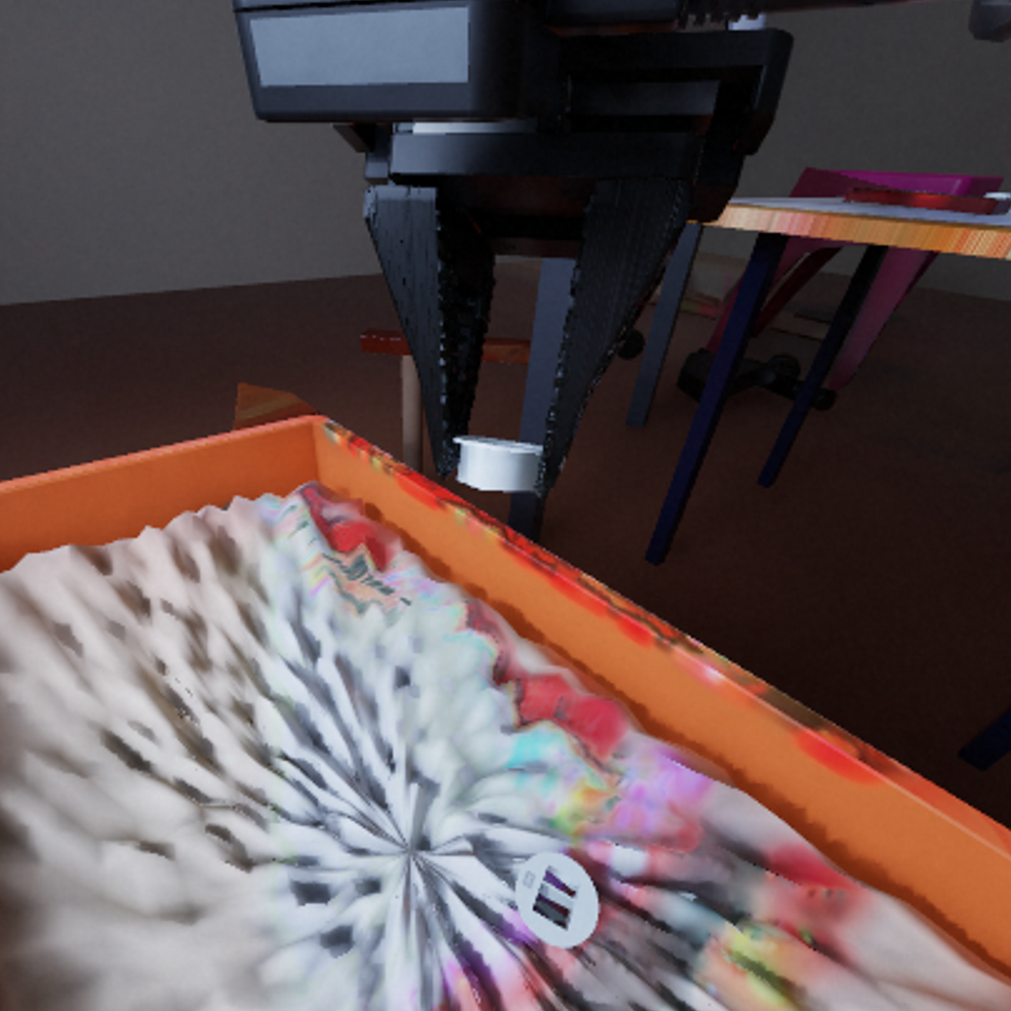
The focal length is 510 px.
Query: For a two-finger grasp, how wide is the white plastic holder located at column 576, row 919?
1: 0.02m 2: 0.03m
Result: 2
